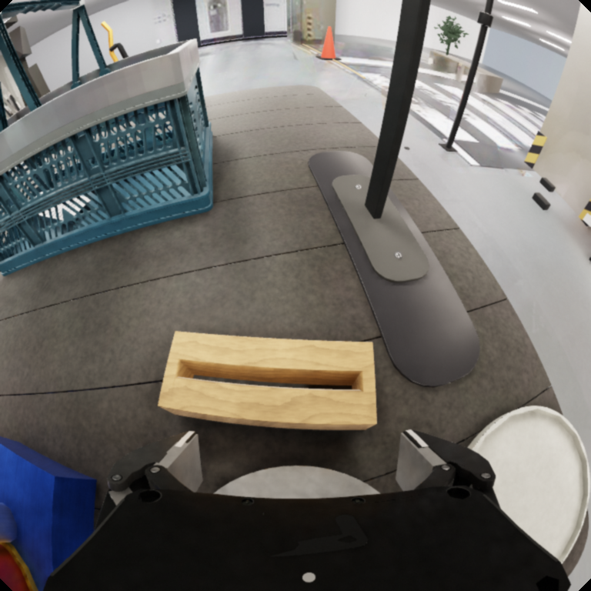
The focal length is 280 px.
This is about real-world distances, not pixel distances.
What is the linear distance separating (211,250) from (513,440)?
0.873 feet

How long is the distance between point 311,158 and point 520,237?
1576 millimetres

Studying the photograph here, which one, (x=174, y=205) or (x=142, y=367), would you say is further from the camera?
(x=174, y=205)

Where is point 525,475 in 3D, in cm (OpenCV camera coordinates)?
(15.0, 11.7, 11.3)

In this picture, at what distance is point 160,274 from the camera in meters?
0.209

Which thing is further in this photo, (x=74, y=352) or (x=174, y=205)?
(x=174, y=205)

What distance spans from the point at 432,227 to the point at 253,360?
0.668 ft

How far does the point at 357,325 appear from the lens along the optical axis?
0.183 meters

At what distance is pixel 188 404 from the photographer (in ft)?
0.416

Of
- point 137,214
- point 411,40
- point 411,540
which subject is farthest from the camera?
point 137,214

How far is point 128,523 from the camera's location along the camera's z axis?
0.115 ft

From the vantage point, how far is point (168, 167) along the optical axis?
205 millimetres

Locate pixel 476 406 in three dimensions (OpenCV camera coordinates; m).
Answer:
(0.118, 0.072, 0.148)

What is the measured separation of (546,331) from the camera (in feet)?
2.952

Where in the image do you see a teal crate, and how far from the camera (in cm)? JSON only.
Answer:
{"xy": [185, 171], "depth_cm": 20.9}

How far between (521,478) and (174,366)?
22.7 centimetres

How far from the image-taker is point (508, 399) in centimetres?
14.7

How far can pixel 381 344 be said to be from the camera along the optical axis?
0.575 feet
